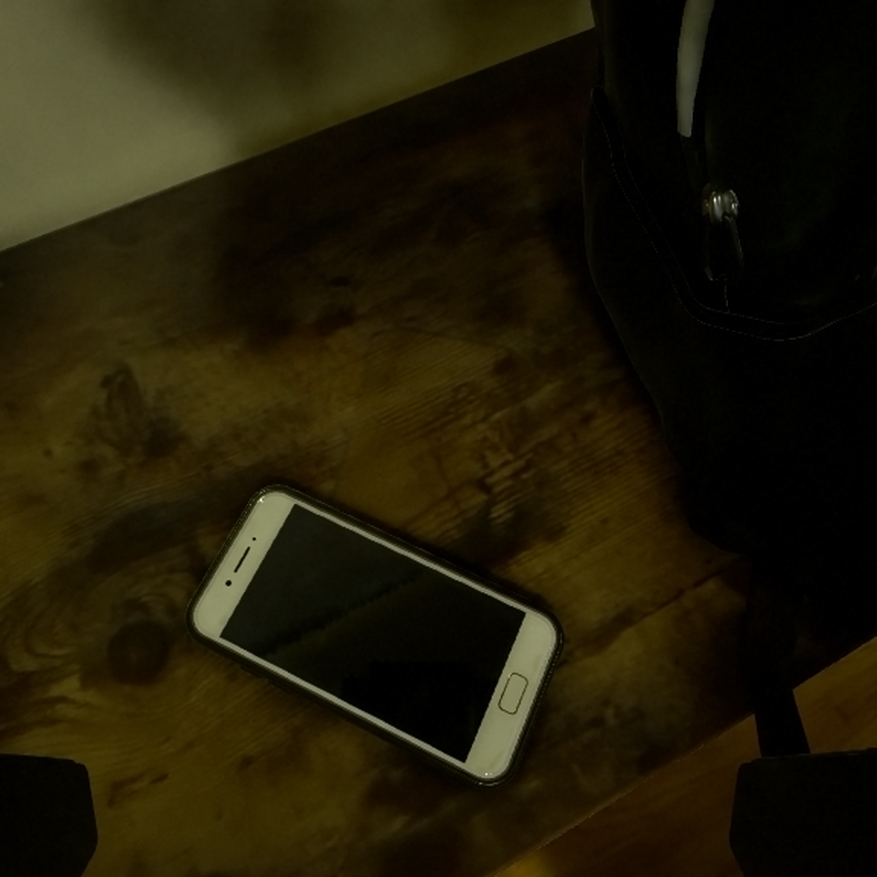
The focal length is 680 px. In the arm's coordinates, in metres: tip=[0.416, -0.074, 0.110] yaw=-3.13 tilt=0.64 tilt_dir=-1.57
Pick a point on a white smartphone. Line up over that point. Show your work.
White smartphone: pixel (433, 699)
Spot straight below the gripper: (420, 737)
Gap right in the image ≈ 0.004 m
Gap up in the image ≈ 0.014 m
Image right, in the arm's axes = (cos(yaw), sin(yaw)) = (cos(-3.13), sin(-3.13)) = (-1.000, -0.012)
Image up, in the arm's axes = (-sin(yaw), cos(yaw)) = (0.012, -1.000)
Move = gap right * image right + gap up * image up = 0.004 * (-1.000, -0.012) + 0.014 * (0.012, -1.000) = (-0.004, -0.014) m
Target = tip + move = (0.416, -0.074) + (-0.004, -0.014) = (0.412, -0.088) m
Distance to move = sqrt((-0.004)^2 + (-0.014)^2) = 0.015 m
Lined up before moving (within 0.02 m)? 0.015 < 0.02, so yes
